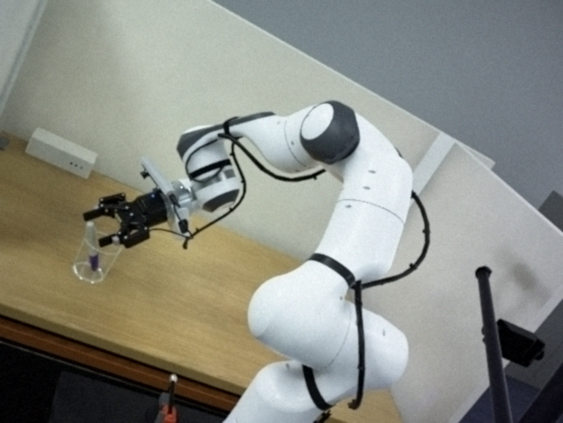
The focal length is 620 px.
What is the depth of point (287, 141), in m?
1.15
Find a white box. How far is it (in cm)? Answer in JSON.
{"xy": [45, 151], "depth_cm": 170.8}
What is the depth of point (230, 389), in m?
1.33
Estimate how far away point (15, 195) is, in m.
1.50
